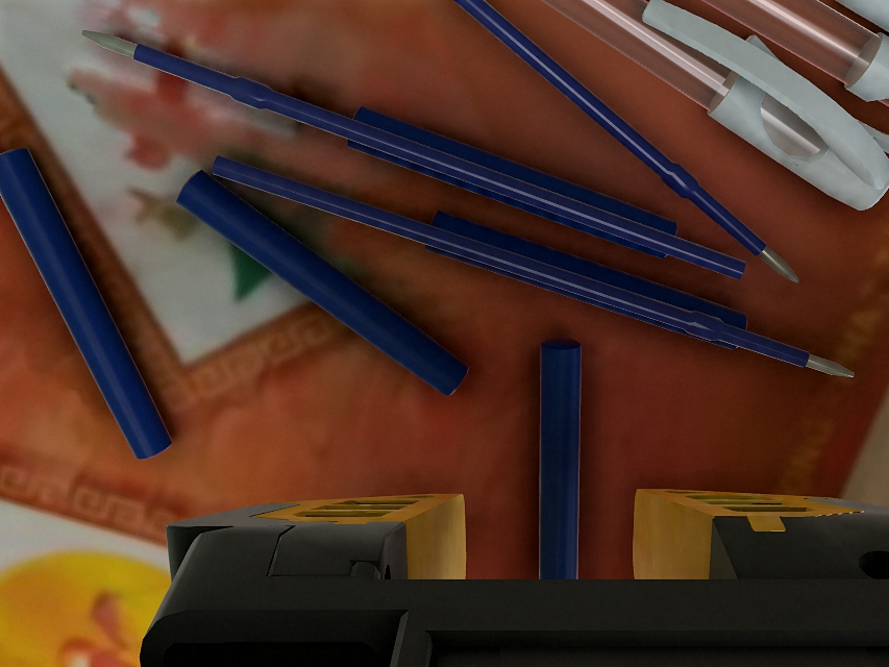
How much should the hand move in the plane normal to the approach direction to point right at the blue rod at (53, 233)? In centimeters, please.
Left 8.1 centimeters; up 4.9 centimeters.
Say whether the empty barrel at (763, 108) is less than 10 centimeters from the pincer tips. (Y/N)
Y.
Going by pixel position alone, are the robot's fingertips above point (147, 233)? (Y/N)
N.
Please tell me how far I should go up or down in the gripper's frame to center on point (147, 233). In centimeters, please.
Up 4.8 centimeters.
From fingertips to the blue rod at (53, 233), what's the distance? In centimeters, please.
9.5 centimeters.
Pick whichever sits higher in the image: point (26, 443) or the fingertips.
Point (26, 443).
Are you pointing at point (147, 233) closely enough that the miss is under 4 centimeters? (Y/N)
N.
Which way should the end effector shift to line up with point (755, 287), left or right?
Right.
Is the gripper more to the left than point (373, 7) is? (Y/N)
N.
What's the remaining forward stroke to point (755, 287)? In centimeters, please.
1.4 centimeters.
